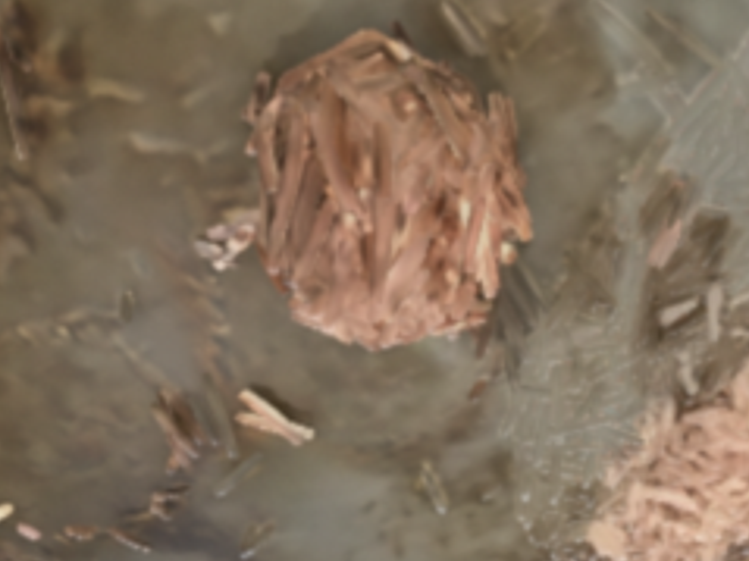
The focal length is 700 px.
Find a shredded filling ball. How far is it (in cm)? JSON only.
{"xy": [418, 205], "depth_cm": 13.9}
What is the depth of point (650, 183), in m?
0.167
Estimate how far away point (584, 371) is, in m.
0.198
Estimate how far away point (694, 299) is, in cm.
18.5
